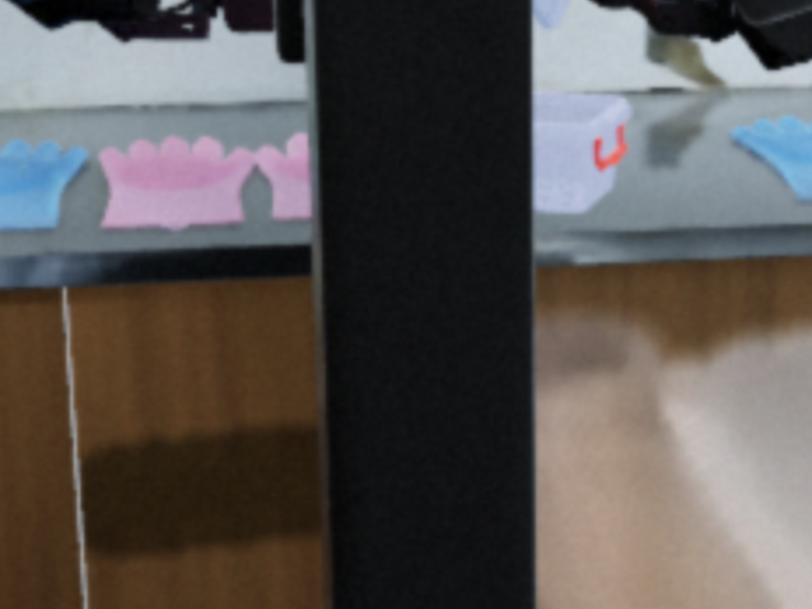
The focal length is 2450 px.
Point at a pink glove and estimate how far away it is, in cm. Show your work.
Pixel: (155, 190)
Endpoints: (108, 183), (240, 183)
Apparent size = 240 - 108 = 132 px
Actual size: about 12.6 cm
Depth = focal length * actual size / apparent size = 2450 * 12.6 / 132 = 233.9 cm
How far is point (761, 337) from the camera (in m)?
2.338
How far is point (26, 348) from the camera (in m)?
2.195
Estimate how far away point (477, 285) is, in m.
1.725
